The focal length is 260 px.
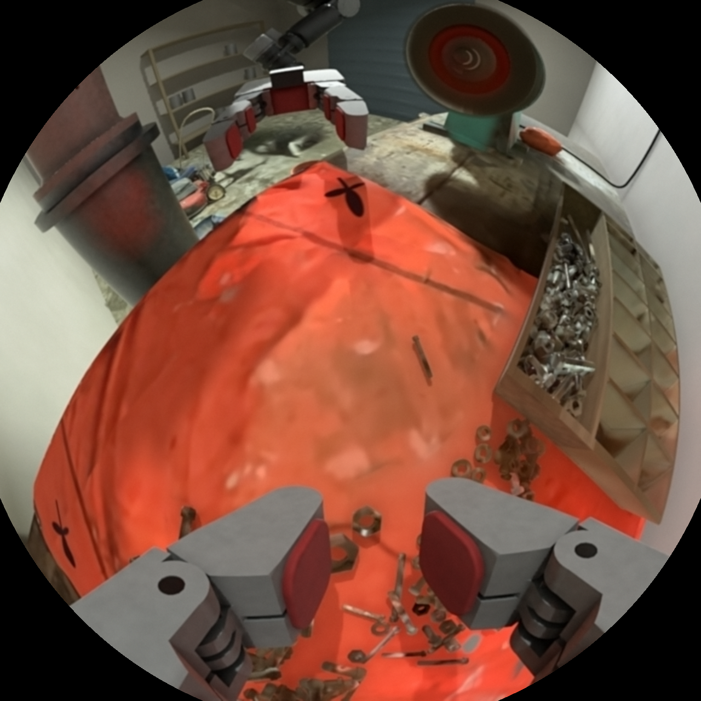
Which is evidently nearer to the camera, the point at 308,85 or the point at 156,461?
the point at 156,461

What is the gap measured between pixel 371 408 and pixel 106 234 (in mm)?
281

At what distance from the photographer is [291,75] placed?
18.1 cm

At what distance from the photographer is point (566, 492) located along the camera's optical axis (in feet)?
0.39

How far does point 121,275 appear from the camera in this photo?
198mm

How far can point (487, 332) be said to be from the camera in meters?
0.17

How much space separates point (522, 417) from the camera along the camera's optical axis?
0.14 metres

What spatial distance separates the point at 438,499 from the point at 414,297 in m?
0.14

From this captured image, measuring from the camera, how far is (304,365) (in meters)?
0.16

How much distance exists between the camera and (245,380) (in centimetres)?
15.8

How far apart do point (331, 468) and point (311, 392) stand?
47 mm

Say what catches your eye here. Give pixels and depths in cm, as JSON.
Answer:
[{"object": "bench grinder wheel", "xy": [441, 72], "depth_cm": 16.8}]

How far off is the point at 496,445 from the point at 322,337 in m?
0.13

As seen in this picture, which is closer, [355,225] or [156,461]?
[156,461]

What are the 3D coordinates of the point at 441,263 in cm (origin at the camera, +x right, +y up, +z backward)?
(7.4, 7.1, -19.7)

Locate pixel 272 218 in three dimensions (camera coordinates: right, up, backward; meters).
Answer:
(-0.073, 0.124, -0.218)

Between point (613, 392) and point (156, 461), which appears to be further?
point (156, 461)

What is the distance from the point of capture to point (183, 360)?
0.16 meters
